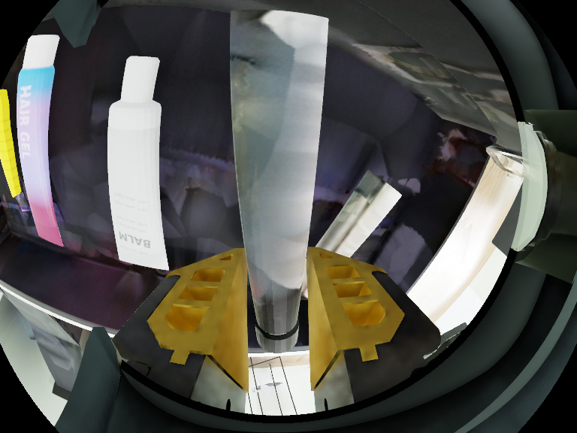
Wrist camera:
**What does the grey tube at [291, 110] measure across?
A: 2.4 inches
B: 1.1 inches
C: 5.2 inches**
B

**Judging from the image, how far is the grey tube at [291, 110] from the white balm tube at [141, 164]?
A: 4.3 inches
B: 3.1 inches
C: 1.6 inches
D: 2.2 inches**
B

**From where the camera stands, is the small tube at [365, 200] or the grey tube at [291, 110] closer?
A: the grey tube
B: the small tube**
A

